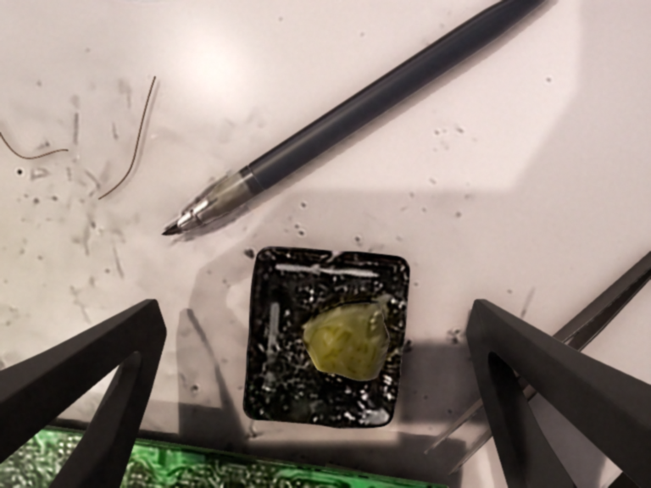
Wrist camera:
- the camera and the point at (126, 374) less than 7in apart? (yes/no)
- Yes.
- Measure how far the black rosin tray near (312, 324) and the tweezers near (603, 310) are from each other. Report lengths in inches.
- My estimate is 3.6in.
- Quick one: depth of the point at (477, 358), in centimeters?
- 10.2cm, roughly.
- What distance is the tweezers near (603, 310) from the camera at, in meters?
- 0.113m, roughly.
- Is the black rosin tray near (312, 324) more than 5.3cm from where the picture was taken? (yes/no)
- Yes.
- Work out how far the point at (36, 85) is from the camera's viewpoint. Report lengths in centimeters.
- Depth: 11.5cm.
